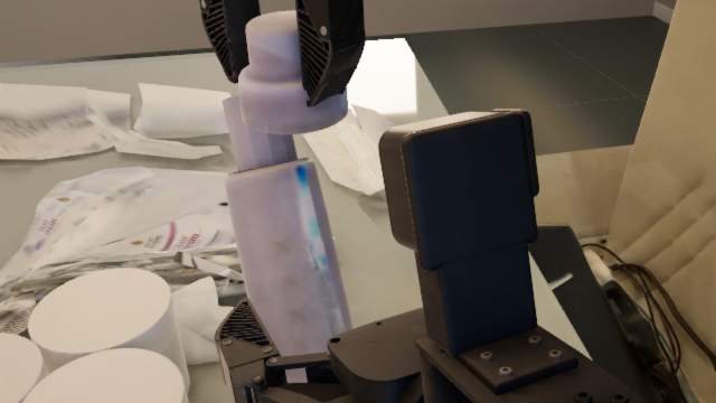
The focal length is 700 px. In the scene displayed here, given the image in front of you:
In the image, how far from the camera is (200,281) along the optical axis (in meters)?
0.612

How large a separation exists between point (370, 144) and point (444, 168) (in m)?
0.656

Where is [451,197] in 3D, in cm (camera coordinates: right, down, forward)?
(2.9, -0.1, 22.0)

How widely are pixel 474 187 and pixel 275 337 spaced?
30.9cm

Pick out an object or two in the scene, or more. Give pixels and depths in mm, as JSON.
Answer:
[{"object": "label", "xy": [58, 206], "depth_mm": 772}]

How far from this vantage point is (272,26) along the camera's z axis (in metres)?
0.381

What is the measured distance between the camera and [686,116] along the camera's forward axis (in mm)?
918

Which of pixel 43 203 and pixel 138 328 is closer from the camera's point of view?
pixel 138 328

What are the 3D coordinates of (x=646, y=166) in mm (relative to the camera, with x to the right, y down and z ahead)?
(409, -50, 998)

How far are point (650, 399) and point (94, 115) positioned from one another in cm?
87.0

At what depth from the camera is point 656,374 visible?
2.969ft

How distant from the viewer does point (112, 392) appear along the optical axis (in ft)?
1.440

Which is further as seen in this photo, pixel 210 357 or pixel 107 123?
pixel 107 123

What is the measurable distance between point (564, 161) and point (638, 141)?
45.9cm

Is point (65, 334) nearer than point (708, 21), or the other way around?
point (65, 334)

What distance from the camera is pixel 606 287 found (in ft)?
3.241

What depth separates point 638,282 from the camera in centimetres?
99.4

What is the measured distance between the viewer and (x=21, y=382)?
45.0 cm
